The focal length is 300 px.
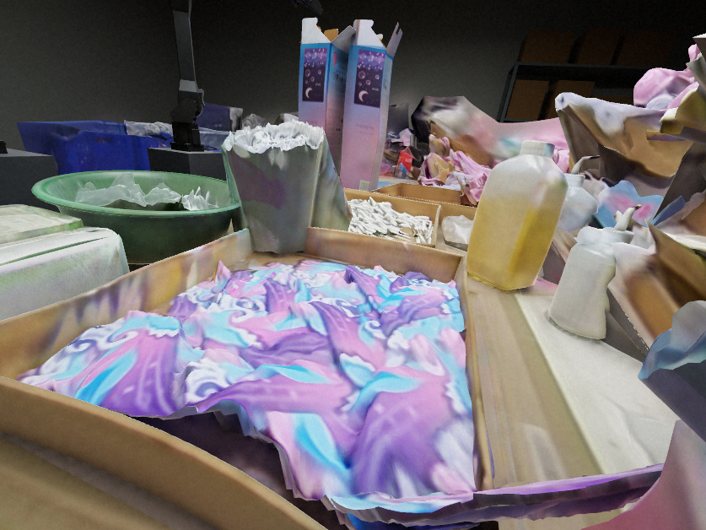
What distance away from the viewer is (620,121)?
47.0 cm

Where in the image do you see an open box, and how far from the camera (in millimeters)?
(372,94), 809 millimeters

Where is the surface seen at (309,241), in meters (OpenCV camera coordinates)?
(-0.073, -0.040, 0.498)

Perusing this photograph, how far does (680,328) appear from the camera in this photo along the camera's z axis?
0.08 meters

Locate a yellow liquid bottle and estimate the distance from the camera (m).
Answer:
(533, 219), 0.413 m

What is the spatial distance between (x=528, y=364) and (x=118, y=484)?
1.122 feet

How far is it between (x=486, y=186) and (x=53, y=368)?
0.53 meters

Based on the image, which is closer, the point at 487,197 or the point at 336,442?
the point at 336,442

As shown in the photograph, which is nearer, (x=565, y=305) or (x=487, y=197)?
(x=565, y=305)

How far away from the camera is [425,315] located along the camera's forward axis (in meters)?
0.31

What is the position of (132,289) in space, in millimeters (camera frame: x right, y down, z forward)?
(-221, 24, 295)

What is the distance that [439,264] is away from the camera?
0.45m

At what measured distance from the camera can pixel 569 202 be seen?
0.48 meters

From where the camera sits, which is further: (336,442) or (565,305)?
(565,305)

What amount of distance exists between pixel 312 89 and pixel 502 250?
0.68 meters

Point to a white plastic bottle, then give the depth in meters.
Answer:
[580,306], 0.359 meters

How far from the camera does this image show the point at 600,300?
1.135ft

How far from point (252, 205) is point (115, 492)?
361 mm

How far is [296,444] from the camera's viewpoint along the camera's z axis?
16.4 centimetres

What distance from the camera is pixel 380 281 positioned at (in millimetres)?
387
